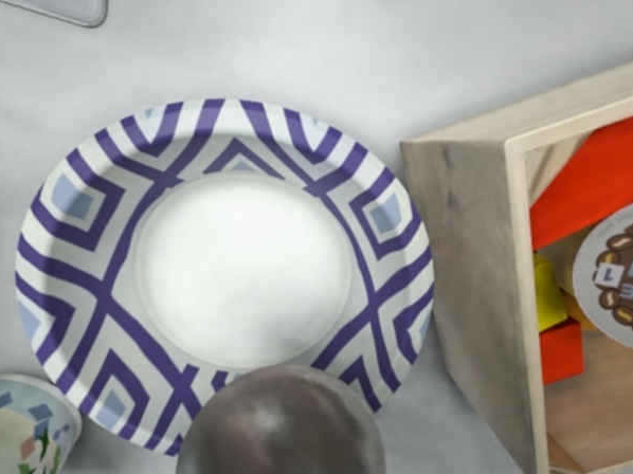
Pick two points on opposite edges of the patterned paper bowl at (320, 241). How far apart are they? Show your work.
True size: about 14.1 cm
Edges: (20, 314), (423, 225)
Size in the image = sqrt((423 - 20)^2 + (314 - 225)^2) = 413 px
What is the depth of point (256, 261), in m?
0.137
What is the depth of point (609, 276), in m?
0.090
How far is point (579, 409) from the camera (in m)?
0.122
